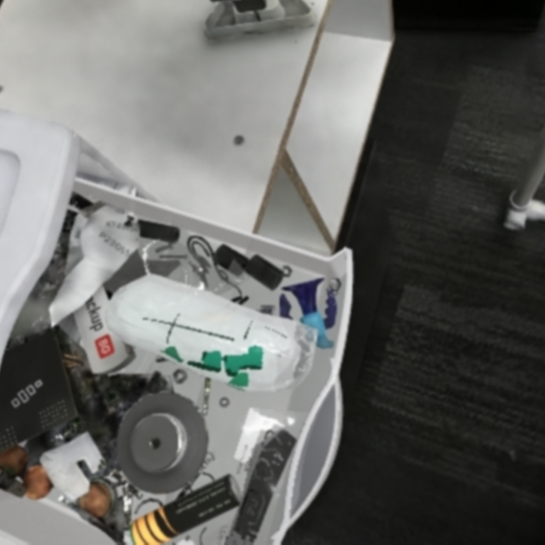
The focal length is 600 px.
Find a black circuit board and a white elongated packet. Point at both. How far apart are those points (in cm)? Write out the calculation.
Black circuit board: pixel (30, 404), depth ≈ 28.2 cm
White elongated packet: pixel (180, 331), depth ≈ 26.5 cm
Gap across the image ≈ 8.3 cm
Depth gap = 28.2 - 26.5 = 1.7 cm
Total distance = √(gap across the image² + depth gap²) = √(8.3² + 1.7²) = 8.5 cm
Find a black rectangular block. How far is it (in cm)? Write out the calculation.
Pixel: (274, 278)
Edge pixels: (248, 261), (280, 283)
Apparent size = √((280 - 248)² + (283 - 261)²) = 39 px
Actual size ≈ 2.0 cm
Depth = focal length · actual size / apparent size = 600 · 2.0 / 39 = 30.8 cm
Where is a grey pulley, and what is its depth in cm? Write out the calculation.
Pixel: (140, 468)
Edge pixels: (127, 478), (198, 407)
Apparent size = √((198 - 127)² + (478 - 407)²) = 100 px
Actual size ≈ 4.5 cm
Depth = focal length · actual size / apparent size = 600 · 4.5 / 100 = 27.0 cm
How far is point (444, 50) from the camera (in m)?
1.405
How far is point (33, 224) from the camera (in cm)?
26.6
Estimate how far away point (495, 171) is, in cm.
129.0
